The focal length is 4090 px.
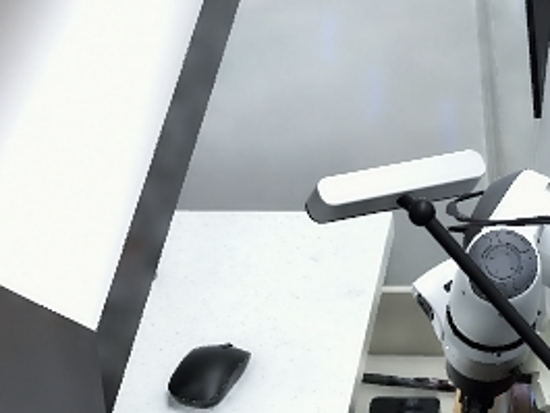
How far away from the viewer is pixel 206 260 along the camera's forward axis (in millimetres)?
4457

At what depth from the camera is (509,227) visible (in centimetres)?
386.7

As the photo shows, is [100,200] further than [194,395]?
No

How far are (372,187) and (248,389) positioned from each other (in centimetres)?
52.0

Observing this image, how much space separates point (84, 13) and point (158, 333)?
910mm

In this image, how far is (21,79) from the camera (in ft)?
11.02

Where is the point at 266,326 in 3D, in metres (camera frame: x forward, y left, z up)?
(4.334, 0.009, -0.128)

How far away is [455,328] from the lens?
12.881 feet

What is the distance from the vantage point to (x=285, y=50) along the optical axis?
14.783 ft

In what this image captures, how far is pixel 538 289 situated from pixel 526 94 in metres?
0.67

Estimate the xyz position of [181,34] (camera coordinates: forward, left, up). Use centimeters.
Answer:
(352.8, 8.1, 14.9)

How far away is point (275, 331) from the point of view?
4325 millimetres

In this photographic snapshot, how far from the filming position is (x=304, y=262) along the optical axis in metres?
4.44

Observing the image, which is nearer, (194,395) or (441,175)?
(441,175)

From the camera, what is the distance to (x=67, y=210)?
3.25 metres

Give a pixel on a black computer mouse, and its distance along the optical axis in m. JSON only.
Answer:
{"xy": [210, 374], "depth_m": 4.212}

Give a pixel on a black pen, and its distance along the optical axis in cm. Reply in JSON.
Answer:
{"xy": [393, 382], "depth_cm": 449.7}

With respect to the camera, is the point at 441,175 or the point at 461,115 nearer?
the point at 441,175

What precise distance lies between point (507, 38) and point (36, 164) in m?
1.28
